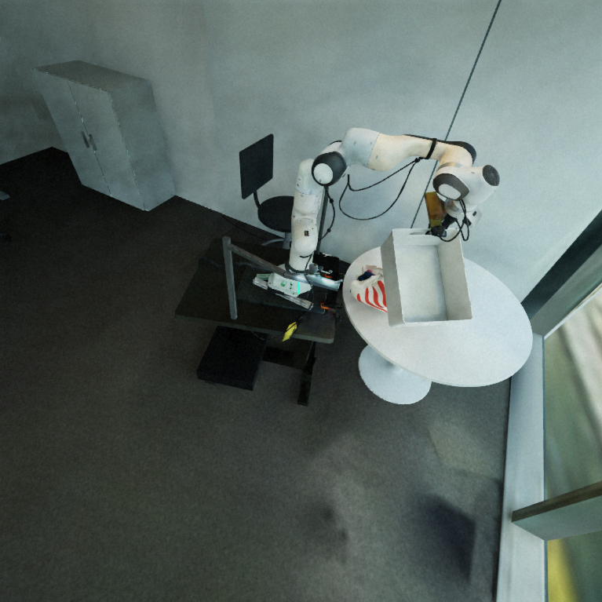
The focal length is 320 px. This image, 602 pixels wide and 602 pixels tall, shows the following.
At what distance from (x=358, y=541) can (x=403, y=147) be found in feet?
5.889

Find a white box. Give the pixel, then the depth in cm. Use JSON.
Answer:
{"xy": [414, 262], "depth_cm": 138.6}

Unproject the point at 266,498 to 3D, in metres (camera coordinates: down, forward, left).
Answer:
(1.048, 1.704, 0.183)

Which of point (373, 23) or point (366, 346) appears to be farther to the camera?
point (366, 346)

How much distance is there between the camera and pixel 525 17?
61.72 inches

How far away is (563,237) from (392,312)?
5.373 feet

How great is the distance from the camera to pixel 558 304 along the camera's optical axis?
2.397m

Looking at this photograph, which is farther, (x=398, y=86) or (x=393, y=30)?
(x=398, y=86)

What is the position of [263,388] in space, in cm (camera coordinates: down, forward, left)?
(58.1, 212.4, 24.9)

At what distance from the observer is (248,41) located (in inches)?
87.41

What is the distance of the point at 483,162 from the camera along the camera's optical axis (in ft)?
6.664

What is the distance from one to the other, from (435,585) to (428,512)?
299 millimetres

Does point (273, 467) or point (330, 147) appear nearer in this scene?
point (330, 147)

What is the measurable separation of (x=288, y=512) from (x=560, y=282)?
235.0 cm

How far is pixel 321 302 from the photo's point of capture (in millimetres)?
1616

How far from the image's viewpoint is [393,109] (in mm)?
2076

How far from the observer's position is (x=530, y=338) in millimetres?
1638

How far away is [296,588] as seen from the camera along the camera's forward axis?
4.842 ft
